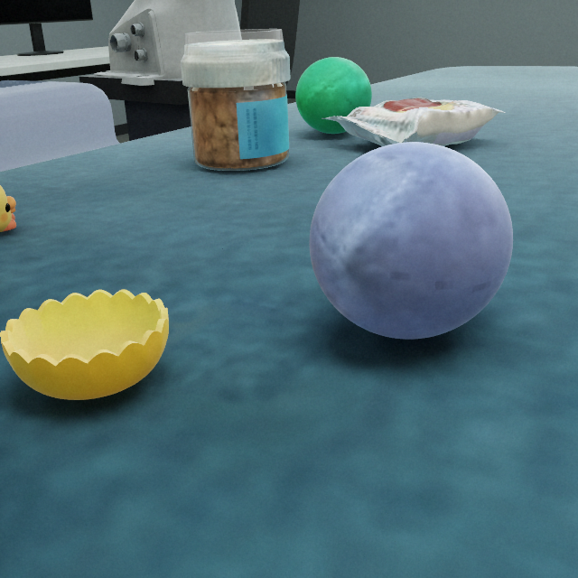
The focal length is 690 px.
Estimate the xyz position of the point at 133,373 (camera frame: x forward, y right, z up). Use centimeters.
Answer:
(18.8, -4.3, -2.3)

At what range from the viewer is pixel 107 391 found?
188 millimetres

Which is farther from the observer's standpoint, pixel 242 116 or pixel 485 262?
pixel 242 116

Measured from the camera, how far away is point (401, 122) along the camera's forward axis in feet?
1.574

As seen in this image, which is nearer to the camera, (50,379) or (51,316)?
(50,379)

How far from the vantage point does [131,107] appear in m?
0.908

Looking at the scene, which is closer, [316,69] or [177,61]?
[316,69]

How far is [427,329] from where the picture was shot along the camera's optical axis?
20.2 centimetres

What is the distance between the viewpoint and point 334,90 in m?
0.542

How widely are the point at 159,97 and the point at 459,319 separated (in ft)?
2.354

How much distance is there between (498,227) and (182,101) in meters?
0.686

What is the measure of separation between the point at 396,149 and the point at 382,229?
2.9cm

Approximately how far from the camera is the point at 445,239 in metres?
0.187

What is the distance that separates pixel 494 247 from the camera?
194 millimetres

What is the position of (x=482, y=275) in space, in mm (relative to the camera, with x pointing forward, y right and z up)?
(194, 55, 4)

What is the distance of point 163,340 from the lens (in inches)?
7.72
